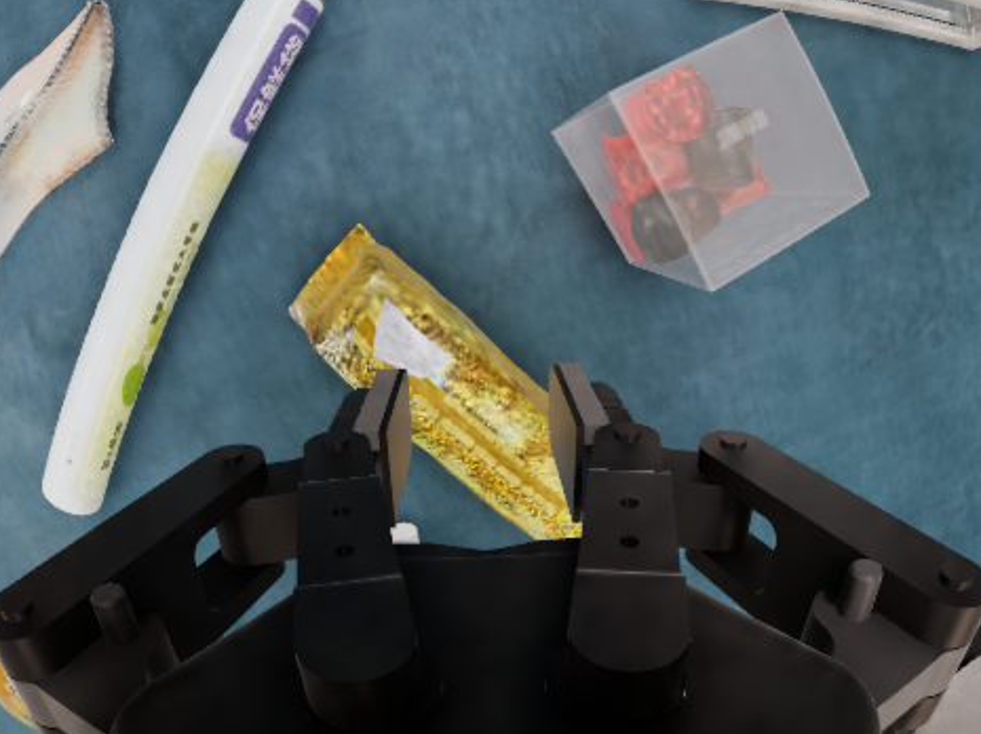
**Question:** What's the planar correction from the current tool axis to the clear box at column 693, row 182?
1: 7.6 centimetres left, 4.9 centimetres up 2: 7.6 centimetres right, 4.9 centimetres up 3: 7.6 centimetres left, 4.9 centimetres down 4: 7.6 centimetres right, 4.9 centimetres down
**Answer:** 2: 7.6 centimetres right, 4.9 centimetres up

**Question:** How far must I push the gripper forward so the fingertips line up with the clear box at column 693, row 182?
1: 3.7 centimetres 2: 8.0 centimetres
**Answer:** 2: 8.0 centimetres

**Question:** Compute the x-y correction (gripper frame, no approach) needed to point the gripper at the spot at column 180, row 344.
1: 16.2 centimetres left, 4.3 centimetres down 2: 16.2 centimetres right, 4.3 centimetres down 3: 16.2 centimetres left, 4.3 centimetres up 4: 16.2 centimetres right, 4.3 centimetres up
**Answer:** 1: 16.2 centimetres left, 4.3 centimetres down

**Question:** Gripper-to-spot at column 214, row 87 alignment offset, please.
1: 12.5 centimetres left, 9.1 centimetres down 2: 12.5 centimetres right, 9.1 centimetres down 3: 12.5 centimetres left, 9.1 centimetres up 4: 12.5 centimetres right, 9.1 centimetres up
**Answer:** 3: 12.5 centimetres left, 9.1 centimetres up

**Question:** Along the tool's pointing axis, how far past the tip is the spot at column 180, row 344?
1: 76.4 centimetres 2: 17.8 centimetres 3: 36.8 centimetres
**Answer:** 2: 17.8 centimetres

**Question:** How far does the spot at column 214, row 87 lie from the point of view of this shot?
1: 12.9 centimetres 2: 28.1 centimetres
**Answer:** 2: 28.1 centimetres

